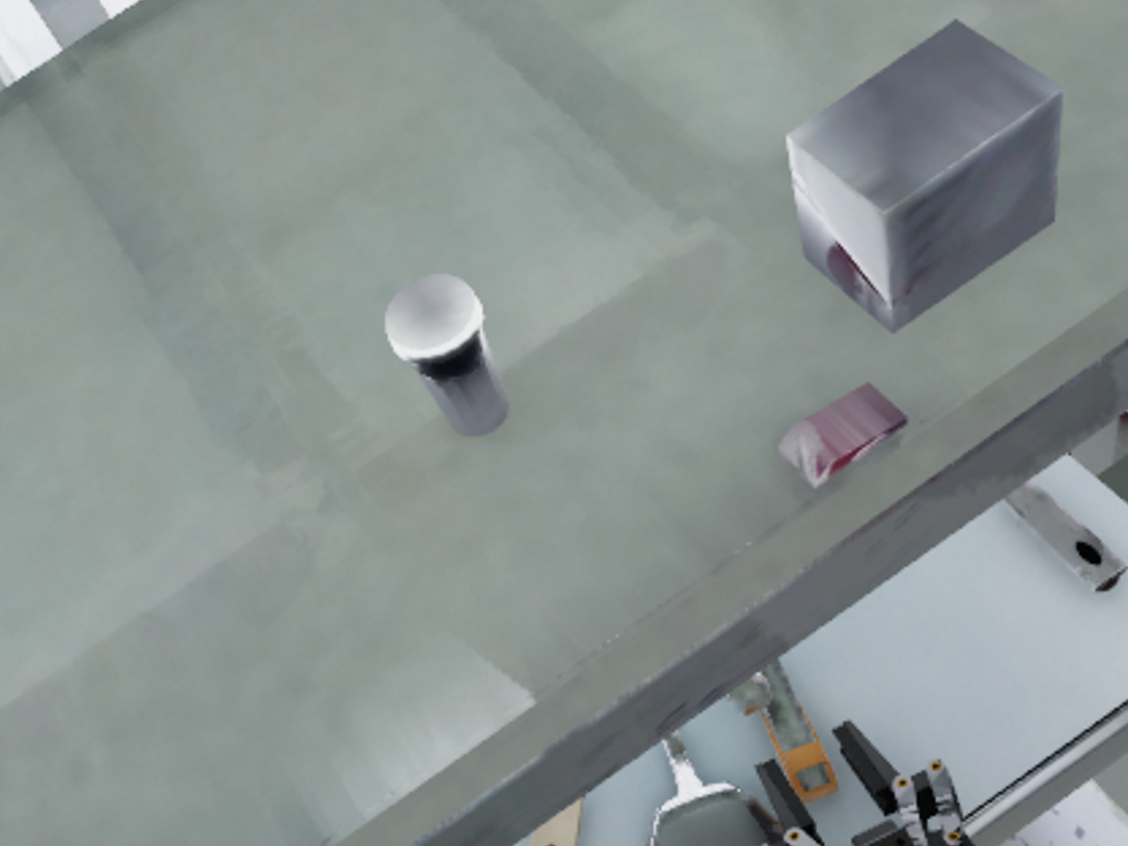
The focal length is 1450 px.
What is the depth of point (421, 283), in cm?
53.2
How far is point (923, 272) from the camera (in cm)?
51.5
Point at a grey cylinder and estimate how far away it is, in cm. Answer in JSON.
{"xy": [437, 351], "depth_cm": 51.5}
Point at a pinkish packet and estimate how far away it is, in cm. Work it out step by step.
Pixel: (812, 451)
Opposite edges: (792, 465), (888, 398)
Size in the image = √((888 − 792)² + (465 − 398)²) = 117 px
Actual size ≈ 4.2 cm
Depth = focal length × actual size / size in the image = 1450 × 4.2 / 117 = 52.1 cm
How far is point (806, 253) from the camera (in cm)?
55.9
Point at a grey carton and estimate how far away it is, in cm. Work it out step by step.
Pixel: (972, 109)
Opposite edges: (805, 258), (1056, 84)
Size in the image = √((1056 − 805)² + (258 − 84)²) = 305 px
Actual size ≈ 10.7 cm
Depth = focal length × actual size / size in the image = 1450 × 10.7 / 305 = 50.9 cm
